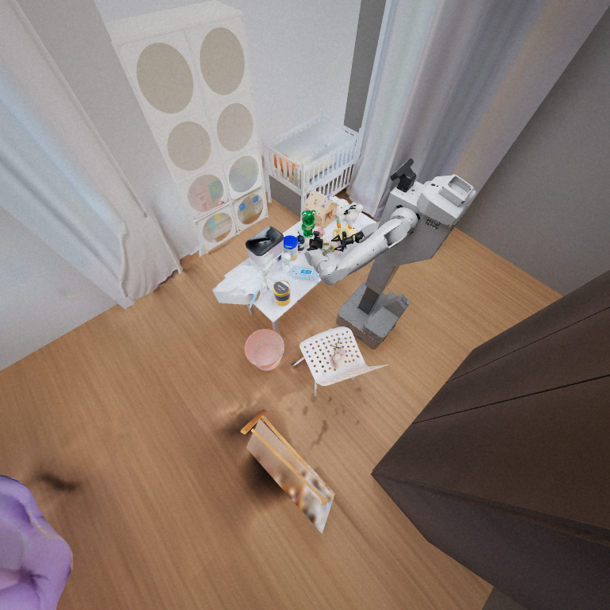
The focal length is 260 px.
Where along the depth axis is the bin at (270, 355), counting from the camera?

2.51 m.

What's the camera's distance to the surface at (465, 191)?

1.34 m.

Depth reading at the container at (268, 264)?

2.02 m.

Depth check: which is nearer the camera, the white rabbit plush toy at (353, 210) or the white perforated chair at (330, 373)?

The white perforated chair.

